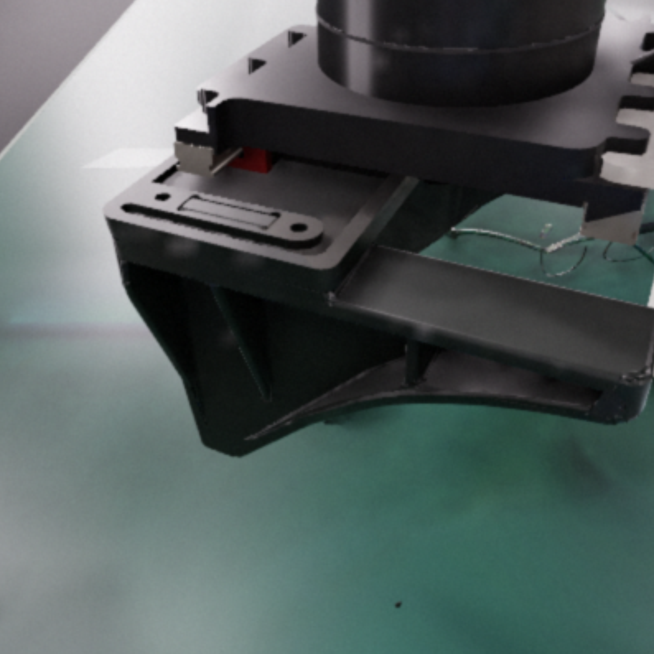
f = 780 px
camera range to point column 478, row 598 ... 0.290m
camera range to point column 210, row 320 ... 0.178m
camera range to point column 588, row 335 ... 0.126m
